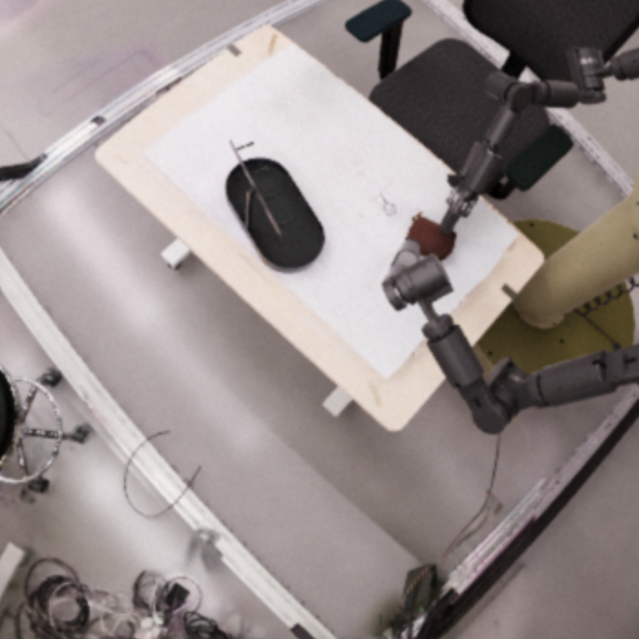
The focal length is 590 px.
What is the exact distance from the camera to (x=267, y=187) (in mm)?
1354

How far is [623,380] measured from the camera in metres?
0.833

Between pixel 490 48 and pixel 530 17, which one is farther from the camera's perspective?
pixel 490 48

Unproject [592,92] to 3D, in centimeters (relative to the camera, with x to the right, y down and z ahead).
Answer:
(63.5, -56.8, 125.2)

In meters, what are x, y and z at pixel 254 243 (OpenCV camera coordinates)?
(-0.142, -0.165, 1.282)

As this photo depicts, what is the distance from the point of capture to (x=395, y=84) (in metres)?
1.709

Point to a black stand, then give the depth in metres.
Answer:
(278,243), 1.318 metres

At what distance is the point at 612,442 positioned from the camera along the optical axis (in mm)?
1879

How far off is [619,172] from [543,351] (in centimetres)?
111.1

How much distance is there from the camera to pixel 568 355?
1.630 meters

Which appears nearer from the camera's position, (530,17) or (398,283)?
(398,283)

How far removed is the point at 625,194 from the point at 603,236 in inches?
48.63

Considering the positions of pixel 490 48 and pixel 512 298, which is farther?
pixel 490 48

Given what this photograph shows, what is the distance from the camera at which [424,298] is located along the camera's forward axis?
968 millimetres

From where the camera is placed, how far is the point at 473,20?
1.697 meters

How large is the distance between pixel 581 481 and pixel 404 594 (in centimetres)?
72.2

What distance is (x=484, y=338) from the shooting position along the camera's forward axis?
63.65 inches

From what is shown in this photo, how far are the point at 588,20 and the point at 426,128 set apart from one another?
0.586m
